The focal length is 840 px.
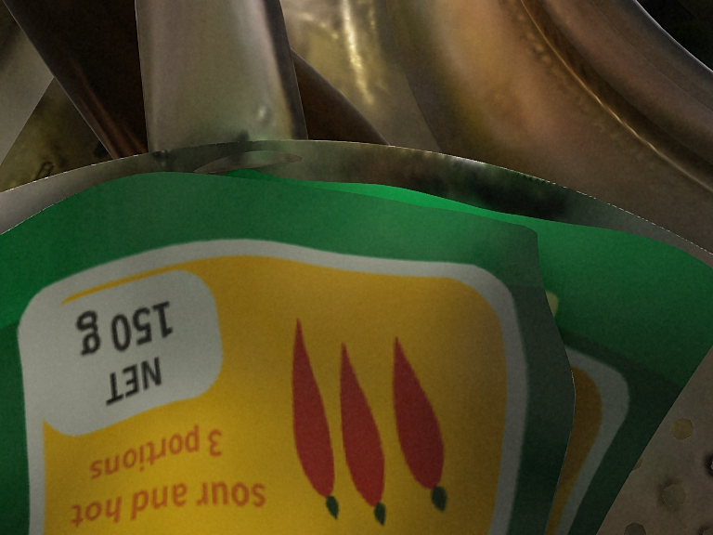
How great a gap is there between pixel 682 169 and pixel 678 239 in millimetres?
93

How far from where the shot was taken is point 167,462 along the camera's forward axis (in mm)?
197

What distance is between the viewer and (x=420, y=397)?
191mm

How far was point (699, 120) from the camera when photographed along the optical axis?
0.912 ft

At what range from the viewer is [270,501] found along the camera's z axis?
7.58 inches

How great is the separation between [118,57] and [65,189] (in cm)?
7.1

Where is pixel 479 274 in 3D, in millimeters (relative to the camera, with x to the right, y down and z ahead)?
(29, 2, 200)

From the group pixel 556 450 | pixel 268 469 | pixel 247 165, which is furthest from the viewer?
pixel 247 165

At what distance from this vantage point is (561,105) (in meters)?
0.306

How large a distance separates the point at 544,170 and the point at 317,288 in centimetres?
13.7

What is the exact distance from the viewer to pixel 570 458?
0.205 metres

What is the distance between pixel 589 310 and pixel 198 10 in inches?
4.89

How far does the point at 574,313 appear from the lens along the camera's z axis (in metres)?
0.204

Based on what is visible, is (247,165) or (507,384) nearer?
(507,384)

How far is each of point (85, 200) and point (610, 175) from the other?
0.591 ft

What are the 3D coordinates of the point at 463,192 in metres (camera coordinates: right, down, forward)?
(0.028, -0.019, 0.218)

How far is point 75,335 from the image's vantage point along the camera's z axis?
19.6cm

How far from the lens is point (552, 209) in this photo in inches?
8.45

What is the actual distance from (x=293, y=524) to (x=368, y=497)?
0.018m

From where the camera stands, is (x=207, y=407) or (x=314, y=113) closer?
(x=207, y=407)

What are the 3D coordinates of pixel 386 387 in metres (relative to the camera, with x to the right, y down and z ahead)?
(0.007, 0.028, 0.194)

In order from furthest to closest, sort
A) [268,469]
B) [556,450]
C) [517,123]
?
[517,123]
[268,469]
[556,450]

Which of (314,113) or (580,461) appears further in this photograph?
(314,113)
